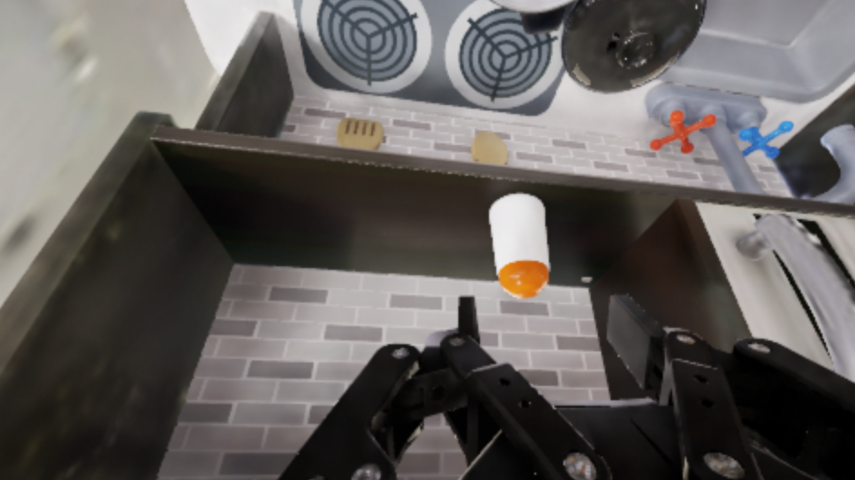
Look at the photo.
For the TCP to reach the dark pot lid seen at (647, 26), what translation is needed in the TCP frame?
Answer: Right 12.4 centimetres; up 17.1 centimetres; forward 20.8 centimetres
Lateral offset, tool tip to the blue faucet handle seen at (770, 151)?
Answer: Right 28.9 centimetres
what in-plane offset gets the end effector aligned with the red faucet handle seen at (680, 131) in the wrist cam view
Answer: Right 18.1 centimetres; up 8.6 centimetres
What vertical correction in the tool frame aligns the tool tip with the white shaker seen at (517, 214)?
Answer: Up 3.4 centimetres
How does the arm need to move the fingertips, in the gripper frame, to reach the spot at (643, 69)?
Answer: Right 13.8 centimetres; up 14.2 centimetres; forward 23.6 centimetres
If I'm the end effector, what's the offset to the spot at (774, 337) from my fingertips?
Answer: Right 12.2 centimetres; down 2.1 centimetres; forward 1.5 centimetres
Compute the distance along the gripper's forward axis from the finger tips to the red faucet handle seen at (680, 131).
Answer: 23.6 centimetres
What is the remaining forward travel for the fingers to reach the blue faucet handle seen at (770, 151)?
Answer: 25.4 centimetres
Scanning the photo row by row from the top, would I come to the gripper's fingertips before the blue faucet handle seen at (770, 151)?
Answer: No
